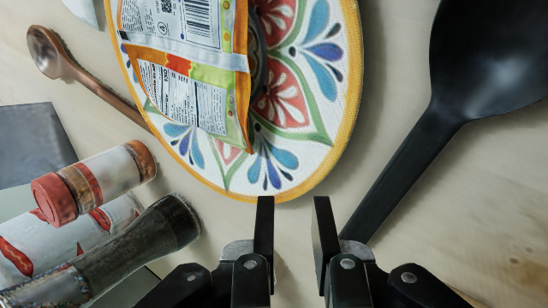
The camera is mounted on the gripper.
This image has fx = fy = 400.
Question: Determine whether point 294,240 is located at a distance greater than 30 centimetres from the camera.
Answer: Yes

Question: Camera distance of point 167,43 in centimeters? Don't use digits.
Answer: Thirty-one centimetres

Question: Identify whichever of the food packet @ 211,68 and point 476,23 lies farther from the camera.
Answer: The food packet @ 211,68

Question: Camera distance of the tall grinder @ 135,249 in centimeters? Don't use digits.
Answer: Forty centimetres

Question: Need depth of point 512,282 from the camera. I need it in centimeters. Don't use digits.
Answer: Twenty-four centimetres

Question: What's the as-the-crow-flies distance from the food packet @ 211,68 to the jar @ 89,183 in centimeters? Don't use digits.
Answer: Twenty-one centimetres

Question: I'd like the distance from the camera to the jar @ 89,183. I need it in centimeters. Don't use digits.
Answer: Forty-one centimetres

